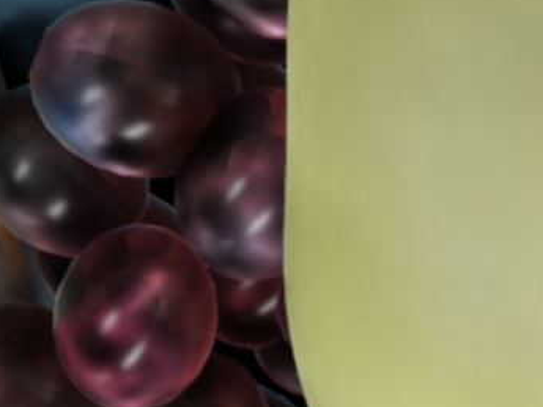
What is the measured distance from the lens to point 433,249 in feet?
0.352

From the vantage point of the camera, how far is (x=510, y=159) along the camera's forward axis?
0.100 metres

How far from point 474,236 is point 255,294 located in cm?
9.6

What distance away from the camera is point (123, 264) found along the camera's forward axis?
178mm

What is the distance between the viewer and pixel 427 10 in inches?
3.78

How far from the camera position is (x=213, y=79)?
0.176 m

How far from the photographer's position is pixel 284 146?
0.564ft

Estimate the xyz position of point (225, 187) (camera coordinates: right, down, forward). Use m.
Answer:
(-0.004, -0.002, 0.173)

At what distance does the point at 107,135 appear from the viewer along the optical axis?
0.572 ft

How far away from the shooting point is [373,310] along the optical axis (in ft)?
0.377

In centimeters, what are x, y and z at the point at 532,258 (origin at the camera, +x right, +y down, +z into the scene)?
(1.5, 0.3, 10.4)

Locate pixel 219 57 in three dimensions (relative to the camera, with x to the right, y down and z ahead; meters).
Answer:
(-0.005, -0.014, 0.178)

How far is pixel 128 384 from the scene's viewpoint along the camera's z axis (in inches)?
7.10
